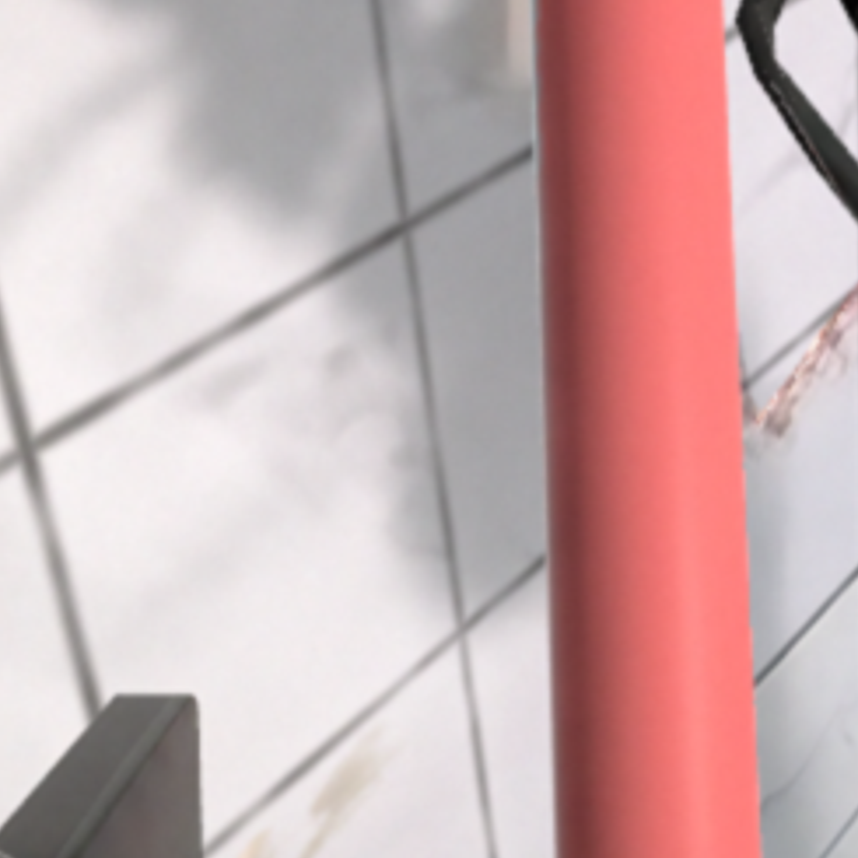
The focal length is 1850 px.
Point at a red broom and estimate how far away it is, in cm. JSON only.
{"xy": [607, 155], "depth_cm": 21.9}
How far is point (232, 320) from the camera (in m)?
0.50
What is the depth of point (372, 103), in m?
0.53
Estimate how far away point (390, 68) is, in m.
0.54
